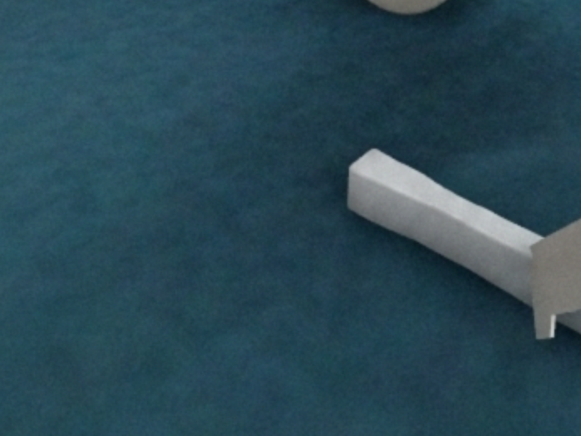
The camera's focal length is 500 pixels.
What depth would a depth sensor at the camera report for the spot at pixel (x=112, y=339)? 5.0in
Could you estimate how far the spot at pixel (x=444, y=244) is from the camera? 5.2in
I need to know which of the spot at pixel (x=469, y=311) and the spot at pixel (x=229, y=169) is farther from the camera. The spot at pixel (x=229, y=169)
